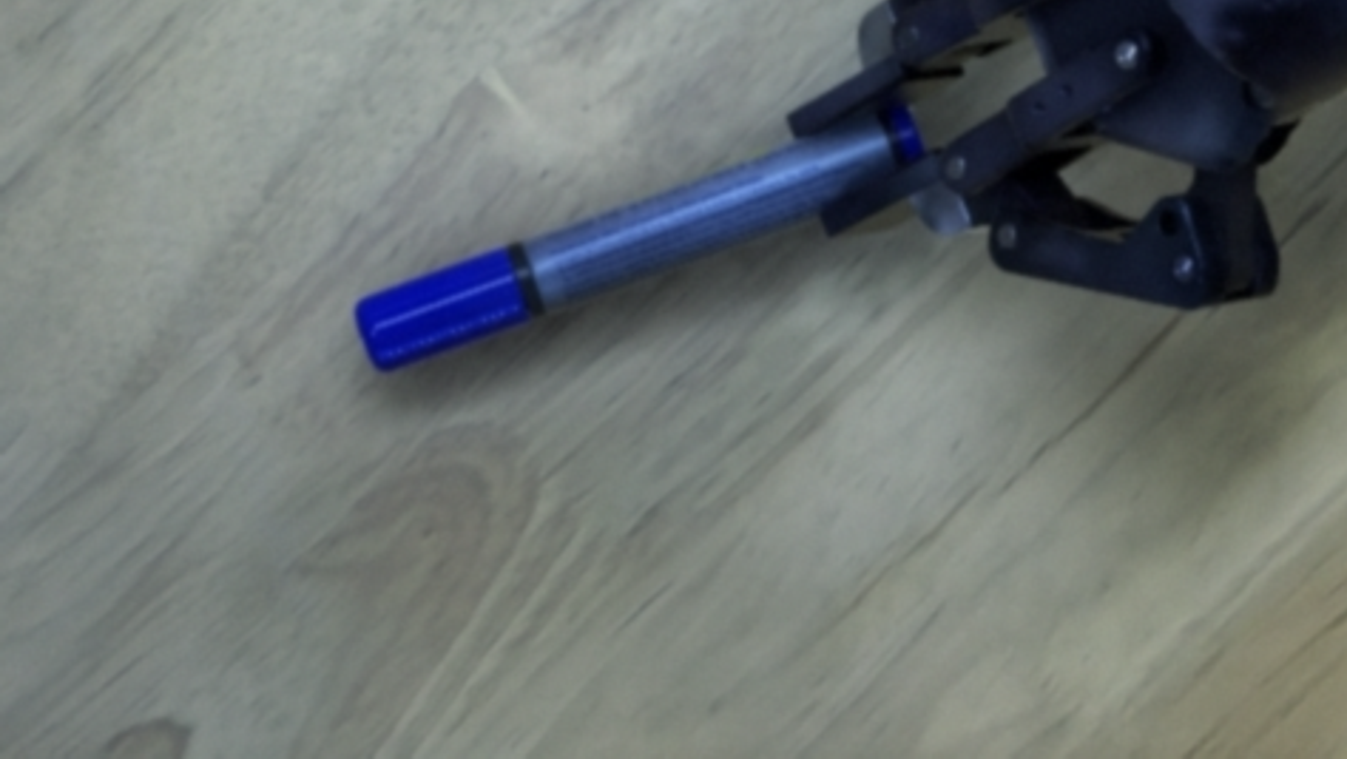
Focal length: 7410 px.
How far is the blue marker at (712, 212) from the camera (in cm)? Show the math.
True size ≈ 9.3 cm
Edge pixels: (517, 282), (920, 138)
Size in the image = √((920 - 517)² + (282 - 138)²) = 428 px
Depth = focal length × true size / size in the image = 7410 × 9.3 / 428 = 161.0 cm
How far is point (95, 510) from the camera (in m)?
1.619
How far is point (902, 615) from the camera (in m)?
1.623
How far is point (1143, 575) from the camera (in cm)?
162.8
